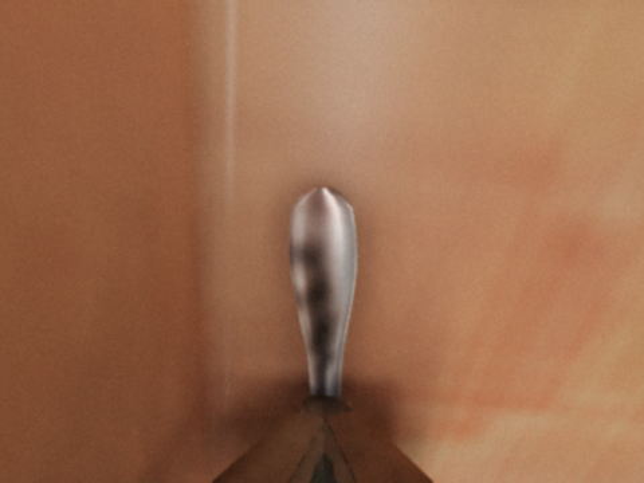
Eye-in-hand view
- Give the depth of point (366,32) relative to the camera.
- I'd say 6.3 cm.
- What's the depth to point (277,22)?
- It's roughly 6.3 cm from the lens.
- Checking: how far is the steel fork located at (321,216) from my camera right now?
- I'd estimate 7.1 cm.
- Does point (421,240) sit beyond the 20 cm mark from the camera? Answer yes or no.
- No.
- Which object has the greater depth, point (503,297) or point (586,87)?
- It's point (503,297).
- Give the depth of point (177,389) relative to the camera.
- About 8.2 cm.
